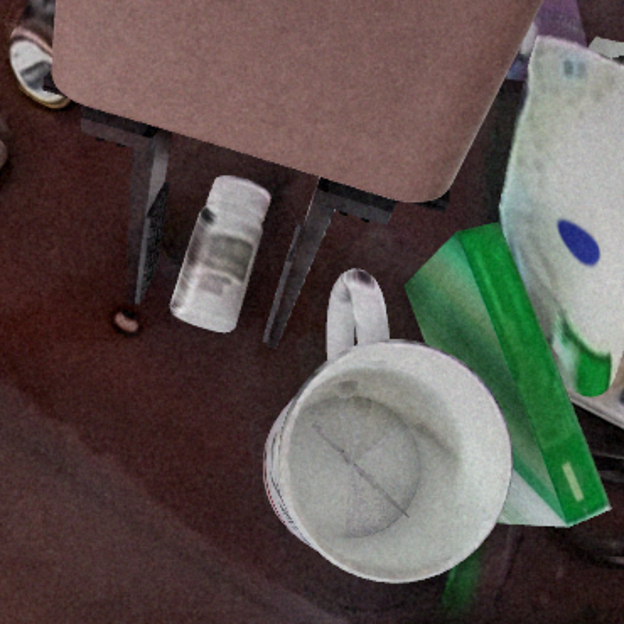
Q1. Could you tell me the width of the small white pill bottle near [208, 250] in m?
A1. 0.029 metres

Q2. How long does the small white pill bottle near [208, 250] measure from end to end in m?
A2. 0.055 metres

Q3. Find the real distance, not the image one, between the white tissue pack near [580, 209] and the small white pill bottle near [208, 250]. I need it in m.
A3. 0.167 metres

